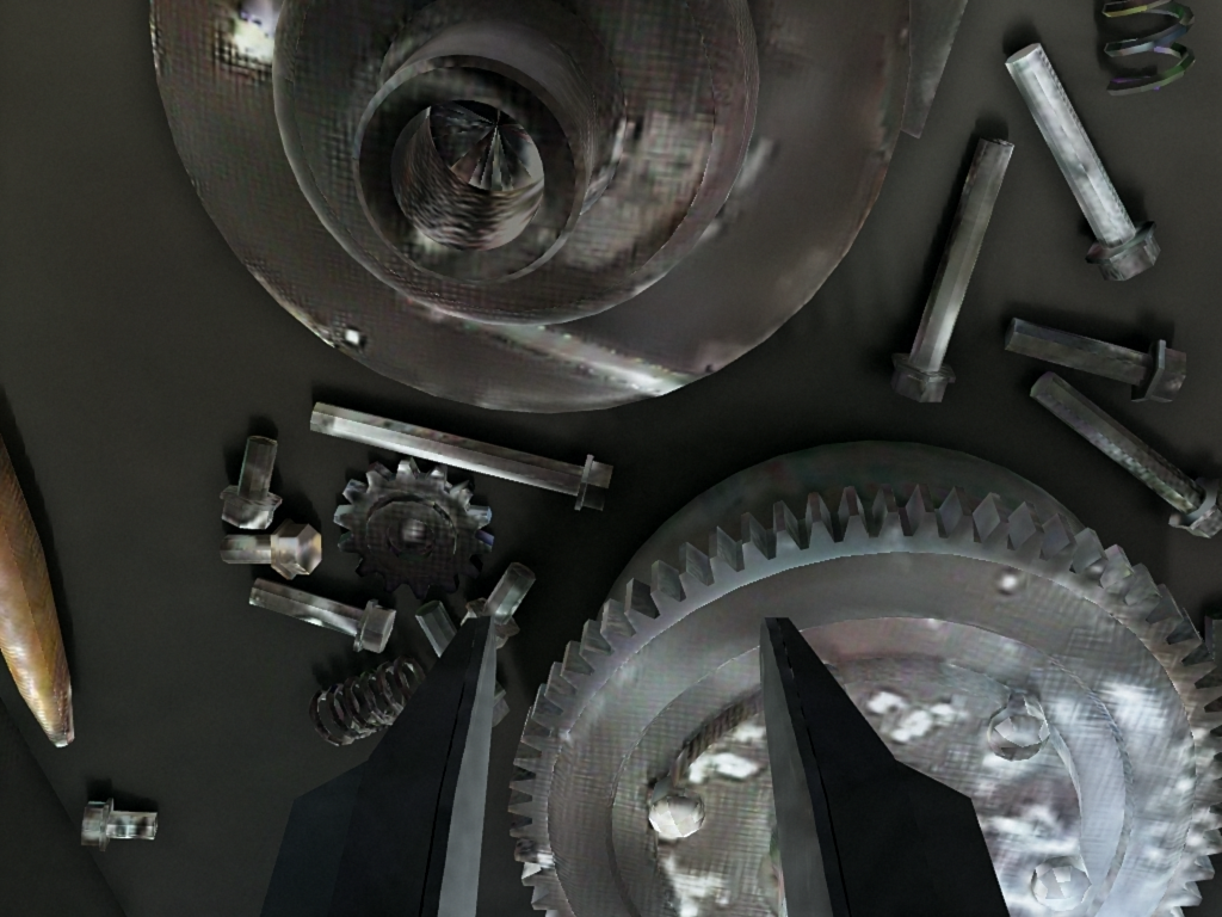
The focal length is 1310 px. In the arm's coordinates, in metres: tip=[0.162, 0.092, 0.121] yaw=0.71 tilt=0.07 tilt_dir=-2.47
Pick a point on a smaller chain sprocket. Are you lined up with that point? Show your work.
Smaller chain sprocket: at (434, 534)
Spot straight below the gripper: (657, 343)
Error right in the image ≈ -0.038 m
Error up in the image ≈ -0.040 m
Image right, in the arm's axes = (cos(yaw), sin(yaw)) = (cos(0.71), sin(0.71)) = (0.758, 0.652)
Image up, in the arm's axes = (-sin(yaw), cos(yaw)) = (-0.652, 0.758)
Move = error right · image right + error up · image up = -0.038 · (0.758, 0.652) + (-0.040) · (-0.652, 0.758) = (-0.003, -0.055) m
New position = tip + move = (0.162, 0.092) + (-0.003, -0.055) = (0.159, 0.037) m
Length of the move = √((-0.003)² + (-0.055)²) = 0.055 m
Lined up (within 0.02 m)? 0.055 ≥ 0.02, so no
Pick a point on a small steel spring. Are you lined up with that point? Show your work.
Small steel spring: at (372, 711)
Spot straight below the gripper: (657, 343)
Error right in the image ≈ -0.051 m
Error up in the image ≈ -0.075 m
Image right, in the arm's axes = (cos(yaw), sin(yaw)) = (cos(0.71), sin(0.71)) = (0.758, 0.652)
Image up, in the arm's axes = (-sin(yaw), cos(yaw)) = (-0.652, 0.758)
Move = error right · image right + error up · image up = -0.051 · (0.758, 0.652) + (-0.075) · (-0.652, 0.758) = (0.010, -0.090) m
New position = tip + move = (0.162, 0.092) + (0.010, -0.090) = (0.172, 0.002) m
Length of the move = √(0.010² + (-0.090)²) = 0.091 m
Lined up (within 0.02 m)? 0.091 ≥ 0.02, so no
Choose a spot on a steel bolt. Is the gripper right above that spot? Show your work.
Steel bolt: at (968, 232)
Spot straight below the gripper: (657, 343)
Error right in the image ≈ 0.045 m
Error up in the image ≈ 0.018 m
Image right, in the arm's axes = (cos(yaw), sin(yaw)) = (cos(0.71), sin(0.71)) = (0.758, 0.652)
Image up, in the arm's axes = (-sin(yaw), cos(yaw)) = (-0.652, 0.758)
Move = error right · image right + error up · image up = 0.045 · (0.758, 0.652) + 0.018 · (-0.652, 0.758) = (0.022, 0.043) m
New position = tip + move = (0.162, 0.092) + (0.022, 0.043) = (0.184, 0.135) m
Length of the move = √(0.022² + 0.043²) = 0.048 m
Lined up (within 0.02 m)? 0.048 ≥ 0.02, so no
